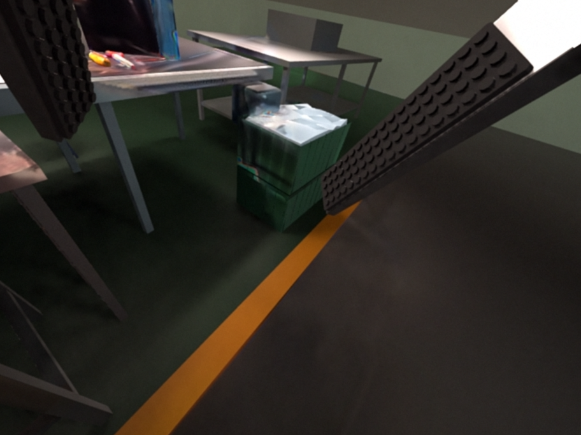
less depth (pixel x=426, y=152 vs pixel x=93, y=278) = Pixel x=426, y=152.
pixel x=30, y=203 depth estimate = 0.46 m.
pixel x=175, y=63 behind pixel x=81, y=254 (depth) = 0.35 m.
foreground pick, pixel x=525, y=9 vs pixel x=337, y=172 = Pixel x=525, y=9.
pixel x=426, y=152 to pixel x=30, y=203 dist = 0.72 m.
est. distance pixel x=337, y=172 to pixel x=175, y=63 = 1.21 m.
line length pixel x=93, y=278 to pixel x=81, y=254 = 0.12 m.
